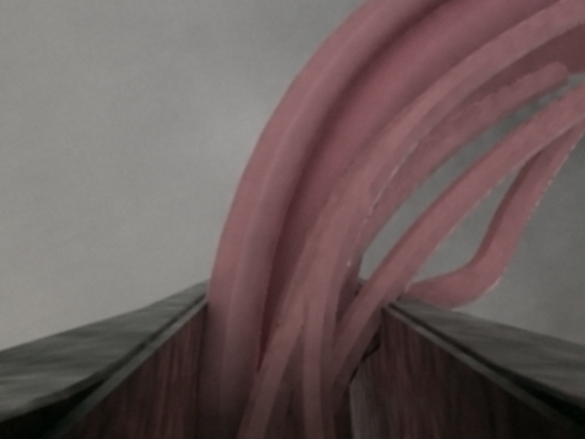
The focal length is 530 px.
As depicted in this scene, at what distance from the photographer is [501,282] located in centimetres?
18.2

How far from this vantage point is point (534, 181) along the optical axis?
7.5 cm

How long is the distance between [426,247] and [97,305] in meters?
0.139

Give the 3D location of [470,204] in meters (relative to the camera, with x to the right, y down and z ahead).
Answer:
(0.023, -0.002, 0.069)

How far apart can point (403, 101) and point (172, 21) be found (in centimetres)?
13.9

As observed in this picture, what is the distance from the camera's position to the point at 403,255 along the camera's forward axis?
6.6cm

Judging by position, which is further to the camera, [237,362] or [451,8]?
[451,8]

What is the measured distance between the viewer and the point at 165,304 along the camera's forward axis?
62 millimetres

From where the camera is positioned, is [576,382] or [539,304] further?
[539,304]

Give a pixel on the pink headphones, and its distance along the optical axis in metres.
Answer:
(299, 356), 0.057 metres

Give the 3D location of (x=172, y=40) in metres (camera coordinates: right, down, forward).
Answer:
(-0.045, -0.067, 0.191)

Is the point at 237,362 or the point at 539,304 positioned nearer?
the point at 237,362

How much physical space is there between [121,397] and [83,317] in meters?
0.155

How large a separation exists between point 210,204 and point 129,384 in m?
0.149

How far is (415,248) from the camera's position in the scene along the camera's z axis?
0.066 m

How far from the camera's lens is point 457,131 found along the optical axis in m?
0.075

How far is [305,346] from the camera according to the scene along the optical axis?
5.7cm

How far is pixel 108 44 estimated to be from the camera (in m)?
0.190
